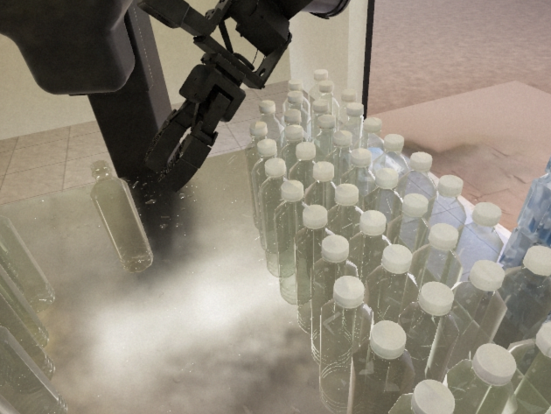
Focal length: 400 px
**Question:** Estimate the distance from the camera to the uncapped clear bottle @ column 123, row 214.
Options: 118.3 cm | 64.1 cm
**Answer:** 64.1 cm

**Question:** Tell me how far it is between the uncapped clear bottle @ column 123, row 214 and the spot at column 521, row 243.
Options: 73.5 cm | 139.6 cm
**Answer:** 139.6 cm

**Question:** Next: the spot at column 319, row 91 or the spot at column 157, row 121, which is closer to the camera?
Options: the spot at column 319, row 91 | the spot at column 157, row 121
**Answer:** the spot at column 319, row 91

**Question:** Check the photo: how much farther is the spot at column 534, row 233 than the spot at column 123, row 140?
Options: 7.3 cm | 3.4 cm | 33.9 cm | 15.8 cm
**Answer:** 33.9 cm

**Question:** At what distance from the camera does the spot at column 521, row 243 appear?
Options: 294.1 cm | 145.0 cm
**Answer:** 145.0 cm

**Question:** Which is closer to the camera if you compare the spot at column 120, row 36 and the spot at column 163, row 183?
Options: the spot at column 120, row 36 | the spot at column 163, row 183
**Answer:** the spot at column 163, row 183

